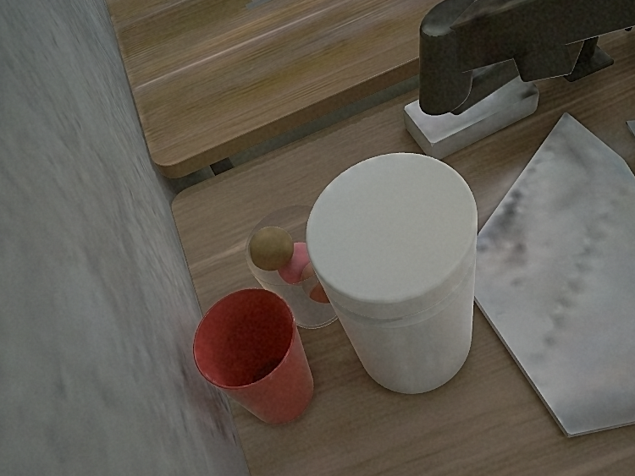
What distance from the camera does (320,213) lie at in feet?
1.19

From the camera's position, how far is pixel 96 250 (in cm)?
36.7

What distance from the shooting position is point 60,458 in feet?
0.71

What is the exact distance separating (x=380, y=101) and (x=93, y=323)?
1.75 metres

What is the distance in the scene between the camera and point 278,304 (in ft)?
1.41

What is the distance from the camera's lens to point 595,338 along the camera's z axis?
0.47m

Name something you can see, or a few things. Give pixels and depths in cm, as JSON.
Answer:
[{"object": "mottled grey-white panel", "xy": [553, 261], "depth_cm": 51.9}, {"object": "red cup", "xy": [263, 350], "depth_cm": 50.4}]

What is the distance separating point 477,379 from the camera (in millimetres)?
478

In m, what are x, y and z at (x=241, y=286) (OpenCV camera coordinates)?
(-0.083, 0.053, 0.590)

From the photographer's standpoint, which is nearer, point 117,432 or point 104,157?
point 117,432

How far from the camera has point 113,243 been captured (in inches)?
16.01

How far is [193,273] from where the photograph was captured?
614mm

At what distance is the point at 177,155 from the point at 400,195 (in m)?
0.40

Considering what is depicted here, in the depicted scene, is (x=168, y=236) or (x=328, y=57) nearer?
(x=168, y=236)

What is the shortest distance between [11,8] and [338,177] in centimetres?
29.1

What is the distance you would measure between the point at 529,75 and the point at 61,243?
375mm

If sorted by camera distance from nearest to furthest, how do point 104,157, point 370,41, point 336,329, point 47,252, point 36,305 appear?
point 36,305
point 47,252
point 104,157
point 336,329
point 370,41

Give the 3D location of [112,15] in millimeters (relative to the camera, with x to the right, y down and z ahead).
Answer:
(-334, -361, 906)
